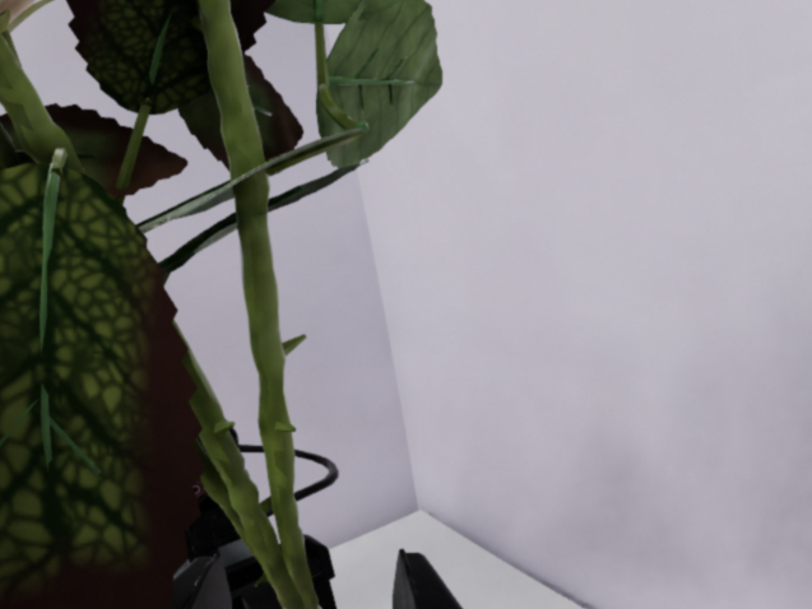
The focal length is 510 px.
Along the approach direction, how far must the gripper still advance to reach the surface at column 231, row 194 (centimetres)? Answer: approx. 1.3 cm
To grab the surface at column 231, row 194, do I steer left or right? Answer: left
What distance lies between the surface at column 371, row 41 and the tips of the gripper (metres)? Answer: approx. 0.087 m
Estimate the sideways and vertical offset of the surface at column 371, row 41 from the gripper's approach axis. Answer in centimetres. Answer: right by 1.0 cm, up by 8.6 cm
